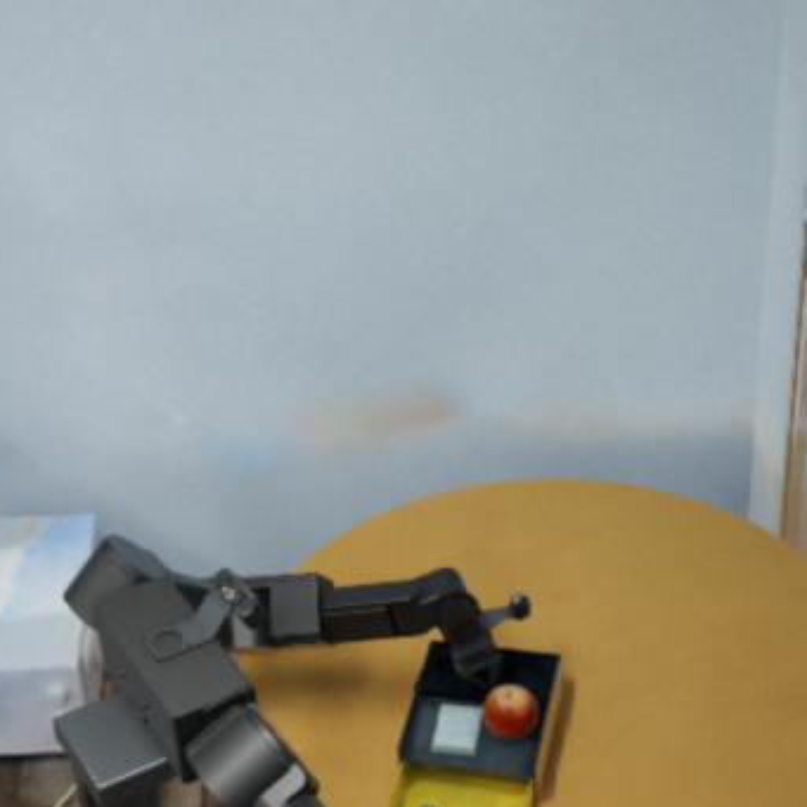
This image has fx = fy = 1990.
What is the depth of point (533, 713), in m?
2.943
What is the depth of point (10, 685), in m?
4.097
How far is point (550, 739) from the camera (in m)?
3.035
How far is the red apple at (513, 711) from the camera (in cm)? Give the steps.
Real size ≈ 8.3 cm
Edge pixels: (483, 711), (539, 711)
Apparent size = 539 − 483 = 56 px
Depth = focal length × real size ÷ apparent size = 1990 × 8.3 ÷ 56 = 294.9 cm
